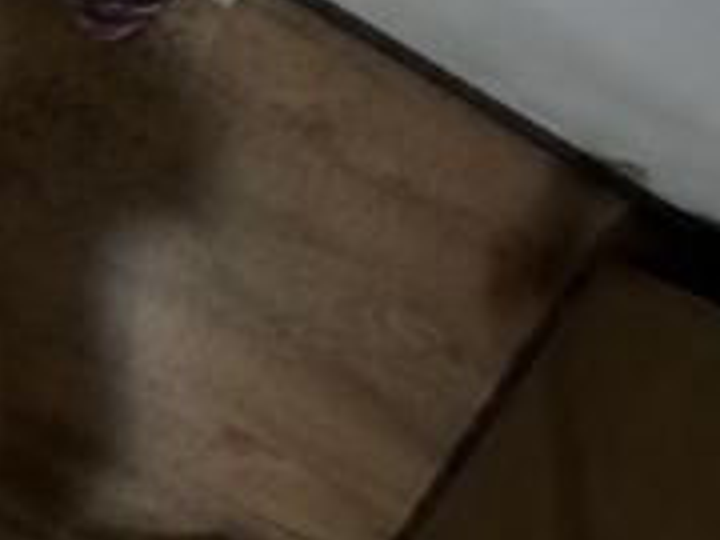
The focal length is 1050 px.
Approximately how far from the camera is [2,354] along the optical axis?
4.236 ft

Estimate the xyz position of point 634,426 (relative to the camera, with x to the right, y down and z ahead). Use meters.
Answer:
(0.248, 0.146, 1.032)

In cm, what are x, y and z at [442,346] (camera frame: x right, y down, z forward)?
(9.9, 9.9, 138.3)

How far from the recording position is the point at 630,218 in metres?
1.389

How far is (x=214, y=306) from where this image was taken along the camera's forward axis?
1.324 m

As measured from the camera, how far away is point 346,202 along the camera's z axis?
1326 mm

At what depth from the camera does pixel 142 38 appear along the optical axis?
1246mm

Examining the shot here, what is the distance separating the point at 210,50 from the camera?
1.262 m

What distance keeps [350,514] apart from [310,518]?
5.3 cm

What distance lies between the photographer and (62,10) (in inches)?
48.17

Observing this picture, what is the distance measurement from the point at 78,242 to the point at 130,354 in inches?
6.27

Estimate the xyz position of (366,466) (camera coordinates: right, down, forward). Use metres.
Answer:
(0.003, 0.259, 1.400)

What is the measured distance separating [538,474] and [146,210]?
552 mm

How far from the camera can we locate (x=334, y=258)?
4.388 feet

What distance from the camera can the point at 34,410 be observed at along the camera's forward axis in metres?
1.312

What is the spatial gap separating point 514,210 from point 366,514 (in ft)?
1.447
